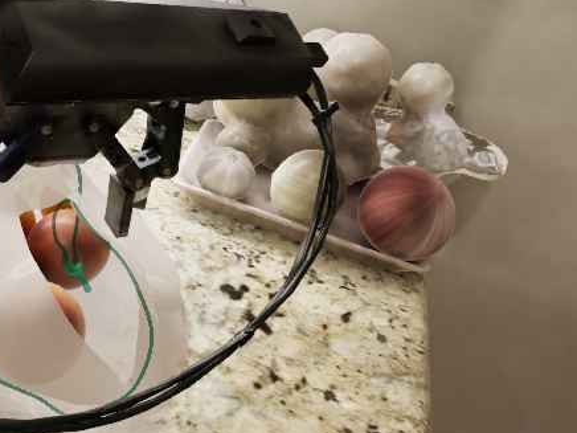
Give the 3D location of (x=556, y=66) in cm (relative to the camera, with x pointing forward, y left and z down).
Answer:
(81.2, -31.4, -17.7)

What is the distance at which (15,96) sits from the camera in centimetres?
20.4

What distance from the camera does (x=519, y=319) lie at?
1003 millimetres

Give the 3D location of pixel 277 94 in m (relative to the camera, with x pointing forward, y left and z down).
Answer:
(0.279, 0.005, -0.053)

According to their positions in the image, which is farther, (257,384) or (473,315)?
(473,315)

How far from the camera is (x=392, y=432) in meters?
0.490

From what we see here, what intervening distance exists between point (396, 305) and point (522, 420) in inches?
24.05

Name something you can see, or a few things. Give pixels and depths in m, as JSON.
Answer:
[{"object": "garlic bulb", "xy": [222, 171], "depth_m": 0.623}, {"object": "red onion", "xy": [397, 219], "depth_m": 0.623}]

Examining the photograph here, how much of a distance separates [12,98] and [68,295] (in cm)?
23.8

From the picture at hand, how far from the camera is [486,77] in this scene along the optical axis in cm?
82.8

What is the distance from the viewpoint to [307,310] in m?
0.576

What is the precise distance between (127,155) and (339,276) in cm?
32.9

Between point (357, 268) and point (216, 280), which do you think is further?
point (357, 268)

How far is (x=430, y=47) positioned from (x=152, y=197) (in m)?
0.402

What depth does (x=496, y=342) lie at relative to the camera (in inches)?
40.55

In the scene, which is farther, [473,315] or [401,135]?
[473,315]

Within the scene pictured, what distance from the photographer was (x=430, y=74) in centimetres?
74.7

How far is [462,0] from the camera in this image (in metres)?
0.787
